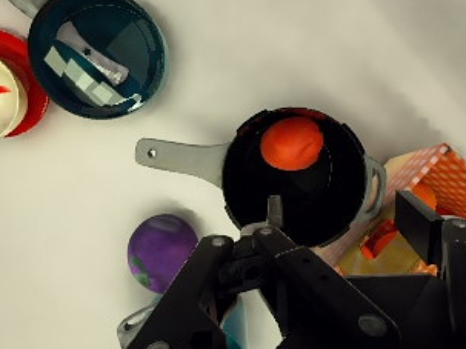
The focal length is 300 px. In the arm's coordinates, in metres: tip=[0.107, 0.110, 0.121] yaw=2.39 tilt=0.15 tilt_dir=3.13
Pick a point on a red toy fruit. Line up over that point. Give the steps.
Red toy fruit: pixel (291, 146)
Where the gripper would land: (297, 168)
Offset right in the image ≈ -0.008 m
Offset up in the image ≈ 0.023 m
Image right, in the arm's axes = (cos(yaw), sin(yaw)) = (cos(2.39), sin(2.39)) = (-0.731, 0.683)
Image up, in the arm's axes = (-sin(yaw), cos(yaw)) = (-0.683, -0.731)
Move = offset right × image right + offset up × image up = -0.008 × (-0.731, 0.683) + 0.023 × (-0.683, -0.731) = (-0.010, -0.022) m
New position = tip + move = (0.107, 0.110) + (-0.010, -0.022) = (0.097, 0.088) m
Distance to move = √((-0.010)² + (-0.022)²) = 0.024 m
Already lined up (within 0.02 m)? 0.024 ≥ 0.02, so no
